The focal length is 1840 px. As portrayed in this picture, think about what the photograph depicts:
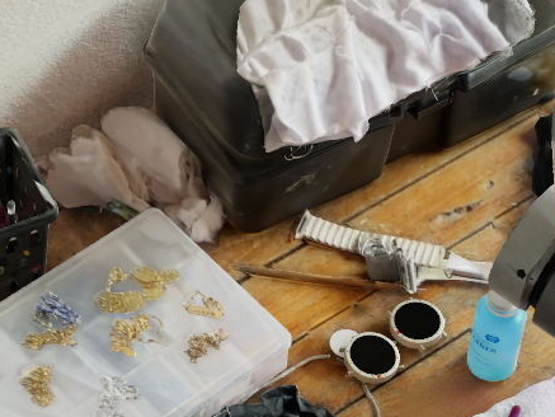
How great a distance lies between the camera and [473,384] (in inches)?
59.86

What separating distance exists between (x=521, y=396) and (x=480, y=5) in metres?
0.330

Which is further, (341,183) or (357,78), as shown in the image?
(341,183)

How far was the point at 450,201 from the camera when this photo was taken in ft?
5.398

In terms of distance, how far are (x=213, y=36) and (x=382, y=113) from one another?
0.523ft

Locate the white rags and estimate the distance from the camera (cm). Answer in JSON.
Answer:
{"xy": [344, 70], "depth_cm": 150.9}

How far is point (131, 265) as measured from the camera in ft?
5.028

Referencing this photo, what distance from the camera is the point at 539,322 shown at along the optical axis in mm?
918

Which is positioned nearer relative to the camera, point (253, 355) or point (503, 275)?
point (503, 275)

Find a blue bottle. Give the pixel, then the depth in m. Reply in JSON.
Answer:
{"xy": [498, 338], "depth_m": 1.474}

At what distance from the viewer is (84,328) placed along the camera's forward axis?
1490mm

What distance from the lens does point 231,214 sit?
159.6 centimetres

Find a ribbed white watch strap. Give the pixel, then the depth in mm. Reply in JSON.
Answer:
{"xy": [353, 238], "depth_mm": 1611}

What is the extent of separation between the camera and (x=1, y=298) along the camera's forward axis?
1.545 metres

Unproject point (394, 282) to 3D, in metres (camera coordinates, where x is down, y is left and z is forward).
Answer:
(0.064, -0.100, 1.585)

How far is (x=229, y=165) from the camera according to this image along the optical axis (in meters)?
1.533

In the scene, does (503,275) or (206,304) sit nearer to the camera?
(503,275)

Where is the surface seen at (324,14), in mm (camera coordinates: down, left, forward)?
(-158, -38, 1504)

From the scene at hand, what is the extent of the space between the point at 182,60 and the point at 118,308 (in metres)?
0.220

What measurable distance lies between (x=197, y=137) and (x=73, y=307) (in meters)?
0.191

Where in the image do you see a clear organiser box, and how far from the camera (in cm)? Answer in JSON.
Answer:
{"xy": [170, 385], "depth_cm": 145.7}
